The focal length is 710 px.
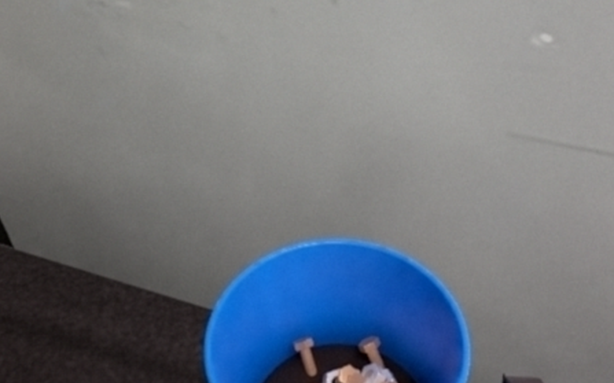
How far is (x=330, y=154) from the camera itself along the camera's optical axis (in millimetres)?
659

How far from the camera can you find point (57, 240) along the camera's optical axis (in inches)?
37.70

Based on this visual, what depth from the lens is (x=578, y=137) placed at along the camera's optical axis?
0.550m

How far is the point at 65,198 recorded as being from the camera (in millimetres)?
880

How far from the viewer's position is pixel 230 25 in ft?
1.977

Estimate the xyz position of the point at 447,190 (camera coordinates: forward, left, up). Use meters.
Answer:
(0.634, -0.122, 0.002)

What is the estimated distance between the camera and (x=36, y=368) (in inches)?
14.64

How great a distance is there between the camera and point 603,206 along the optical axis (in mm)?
583

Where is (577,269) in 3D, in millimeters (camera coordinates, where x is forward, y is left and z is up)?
(639, -235, -67)

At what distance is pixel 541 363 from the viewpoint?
74.0 cm

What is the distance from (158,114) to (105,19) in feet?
0.358

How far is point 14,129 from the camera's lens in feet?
2.709

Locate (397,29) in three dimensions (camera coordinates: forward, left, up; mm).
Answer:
(545, -69, 125)
